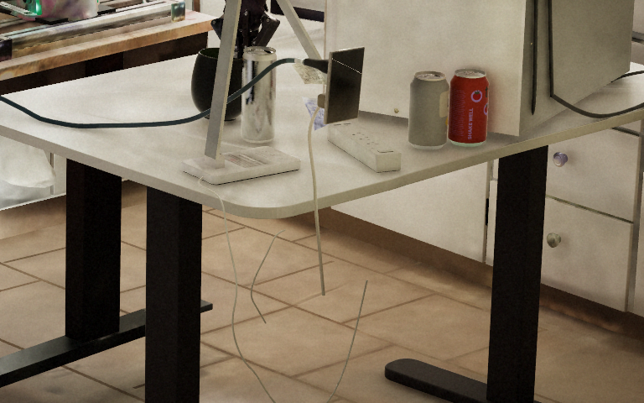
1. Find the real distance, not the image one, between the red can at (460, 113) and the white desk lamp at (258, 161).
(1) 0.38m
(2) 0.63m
(1)
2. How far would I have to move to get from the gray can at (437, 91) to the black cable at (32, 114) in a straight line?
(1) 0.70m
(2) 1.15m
(1)
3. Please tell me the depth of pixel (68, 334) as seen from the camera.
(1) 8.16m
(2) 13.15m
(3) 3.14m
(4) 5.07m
(4)
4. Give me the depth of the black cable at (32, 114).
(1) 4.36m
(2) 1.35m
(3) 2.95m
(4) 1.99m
(1)
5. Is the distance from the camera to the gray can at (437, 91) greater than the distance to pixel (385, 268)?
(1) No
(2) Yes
(1)
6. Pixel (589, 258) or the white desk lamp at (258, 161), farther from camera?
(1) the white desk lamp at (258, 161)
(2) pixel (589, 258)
(2)
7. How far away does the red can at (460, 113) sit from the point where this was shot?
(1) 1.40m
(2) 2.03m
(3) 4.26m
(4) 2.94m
(3)
